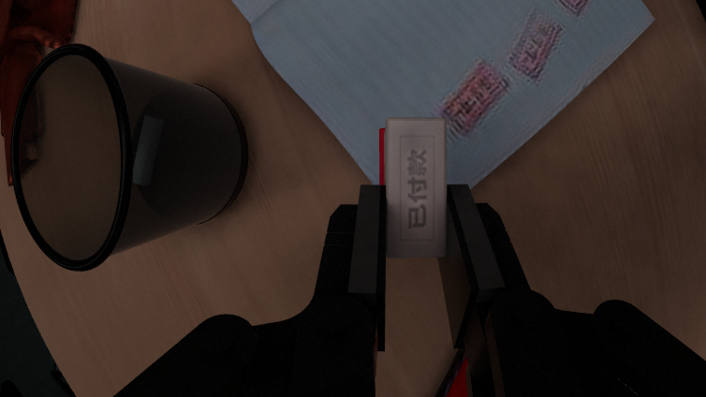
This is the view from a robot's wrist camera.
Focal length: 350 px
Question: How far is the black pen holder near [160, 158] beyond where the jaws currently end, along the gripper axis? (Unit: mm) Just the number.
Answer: 24

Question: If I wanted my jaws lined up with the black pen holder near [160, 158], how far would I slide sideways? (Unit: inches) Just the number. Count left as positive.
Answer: 3.4

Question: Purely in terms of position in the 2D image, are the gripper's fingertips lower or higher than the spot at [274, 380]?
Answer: higher

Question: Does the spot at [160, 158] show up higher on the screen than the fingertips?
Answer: yes

